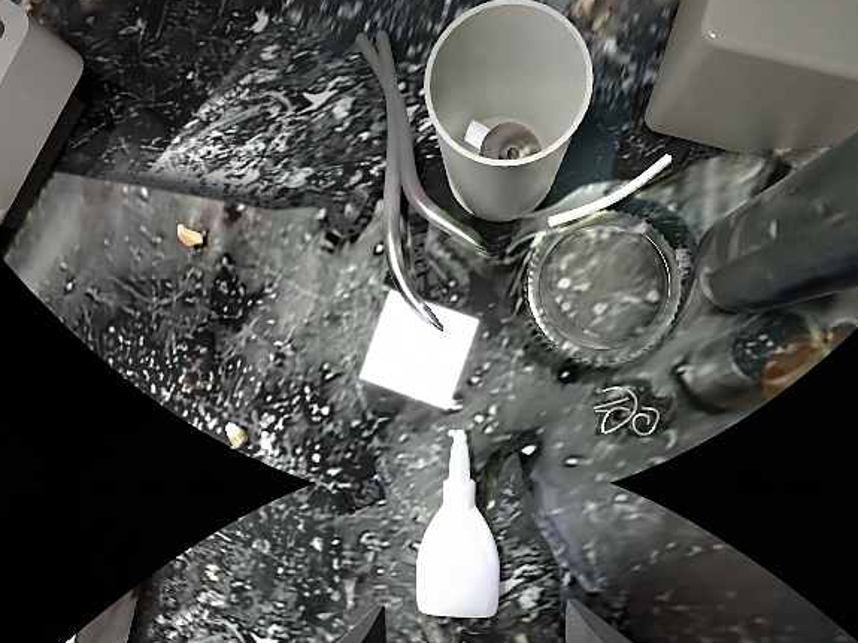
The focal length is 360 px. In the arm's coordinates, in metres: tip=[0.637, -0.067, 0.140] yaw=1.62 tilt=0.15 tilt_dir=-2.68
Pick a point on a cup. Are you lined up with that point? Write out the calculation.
Cup: at (531, 39)
Where the gripper would land: (478, 533)
Offset right in the picture ≈ 0.021 m
Offset up in the picture ≈ 0.205 m
Picture right, in the arm's axes = (cos(yaw), sin(yaw)) = (cos(1.62), sin(1.62)) = (-0.049, 0.999)
Picture up, in the arm's axes = (-sin(yaw), cos(yaw)) = (-0.999, -0.049)
Move = offset right × picture right + offset up × picture up = 0.021 × (-0.049, 0.999) + 0.205 × (-0.999, -0.049) = (-0.206, 0.011) m
New position = tip + move = (0.637, -0.067) + (-0.206, 0.011) = (0.431, -0.056) m
Length of the move = √((-0.206)² + 0.011²) = 0.206 m
Lined up (within 0.02 m)? 0.206 ≥ 0.02, so no
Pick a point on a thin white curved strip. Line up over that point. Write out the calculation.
Thin white curved strip: at (622, 191)
Where the gripper would land: (478, 533)
Offset right in the picture ≈ 0.068 m
Offset up in the picture ≈ 0.162 m
Picture right, in the arm's axes = (cos(yaw), sin(yaw)) = (cos(1.62), sin(1.62)) = (-0.049, 0.999)
Picture up, in the arm's axes = (-sin(yaw), cos(yaw)) = (-0.999, -0.049)
Move = offset right × picture right + offset up × picture up = 0.068 × (-0.049, 0.999) + 0.162 × (-0.999, -0.049) = (-0.165, 0.060) m
New position = tip + move = (0.637, -0.067) + (-0.165, 0.060) = (0.472, -0.007) m
Length of the move = √((-0.165)² + 0.060²) = 0.176 m
Lined up already (within 0.02 m)? 0.176 ≥ 0.02, so no
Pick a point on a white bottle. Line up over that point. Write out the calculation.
White bottle: at (469, 591)
Where the gripper would land: (478, 533)
Offset right in the picture ≈ -0.004 m
Offset up in the picture ≈ -0.027 m
Picture right, in the arm's axes = (cos(yaw), sin(yaw)) = (cos(1.62), sin(1.62)) = (-0.049, 0.999)
Picture up, in the arm's axes = (-sin(yaw), cos(yaw)) = (-0.999, -0.049)
Move = offset right × picture right + offset up × picture up = -0.004 × (-0.049, 0.999) + (-0.027) × (-0.999, -0.049) = (0.027, -0.003) m
New position = tip + move = (0.637, -0.067) + (0.027, -0.003) = (0.664, -0.070) m
Length of the move = √(0.027² + (-0.003)²) = 0.027 m
Lined up already (within 0.02 m)? 0.027 ≥ 0.02, so no
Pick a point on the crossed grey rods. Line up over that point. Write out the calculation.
Crossed grey rods: at (399, 151)
Where the gripper would land: (478, 533)
Offset right in the picture ≈ -0.040 m
Offset up in the picture ≈ 0.185 m
Picture right, in the arm's axes = (cos(yaw), sin(yaw)) = (cos(1.62), sin(1.62)) = (-0.049, 0.999)
Picture up, in the arm's axes = (-sin(yaw), cos(yaw)) = (-0.999, -0.049)
Move = offset right × picture right + offset up × picture up = -0.040 × (-0.049, 0.999) + 0.185 × (-0.999, -0.049) = (-0.183, -0.049) m
New position = tip + move = (0.637, -0.067) + (-0.183, -0.049) = (0.454, -0.116) m
Length of the move = √((-0.183)² + (-0.049)²) = 0.189 m
Lined up already (within 0.02 m)? 0.189 ≥ 0.02, so no
